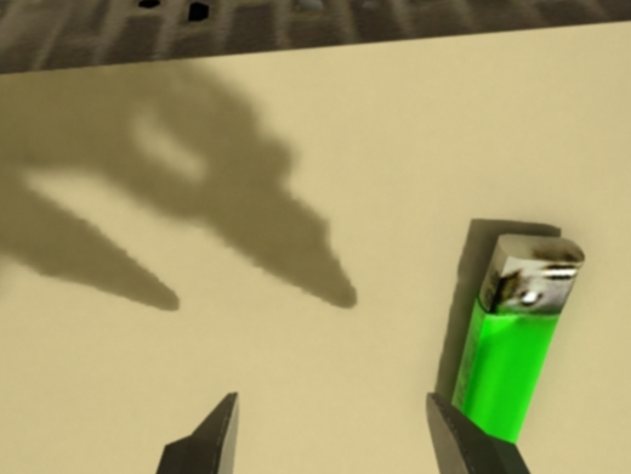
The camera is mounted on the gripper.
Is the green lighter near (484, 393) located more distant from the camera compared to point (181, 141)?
Yes.
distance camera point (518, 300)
Somewhere near 18.1 centimeters.
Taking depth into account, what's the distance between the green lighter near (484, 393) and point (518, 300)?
The distance is about 3.9 centimeters.
